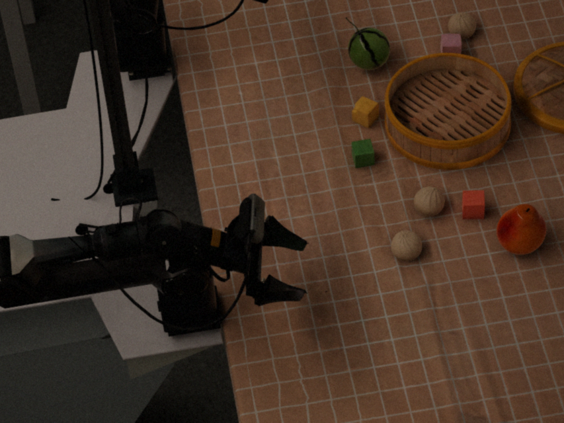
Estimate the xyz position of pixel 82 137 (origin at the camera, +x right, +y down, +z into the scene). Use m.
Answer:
(-0.358, -0.132, 3.329)

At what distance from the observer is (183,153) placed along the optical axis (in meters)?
4.287

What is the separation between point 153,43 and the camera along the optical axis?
11.001 ft

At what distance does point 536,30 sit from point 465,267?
1.897ft

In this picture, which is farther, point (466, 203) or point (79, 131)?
point (79, 131)

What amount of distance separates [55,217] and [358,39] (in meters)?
0.628

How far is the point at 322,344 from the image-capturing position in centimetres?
297.8

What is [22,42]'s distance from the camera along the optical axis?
402.9 centimetres

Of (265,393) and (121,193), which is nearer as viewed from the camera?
(265,393)

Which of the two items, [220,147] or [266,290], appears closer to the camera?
[266,290]

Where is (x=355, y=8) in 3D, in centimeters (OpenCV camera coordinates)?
(13.8, -38.2, 348.2)

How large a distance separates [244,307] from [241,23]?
2.205 feet

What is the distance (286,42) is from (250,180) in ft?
1.126

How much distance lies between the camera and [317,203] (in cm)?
317.3

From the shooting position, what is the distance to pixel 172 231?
2845mm

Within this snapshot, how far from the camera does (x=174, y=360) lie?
303.9 cm

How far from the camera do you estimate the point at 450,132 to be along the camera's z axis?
10.590 feet
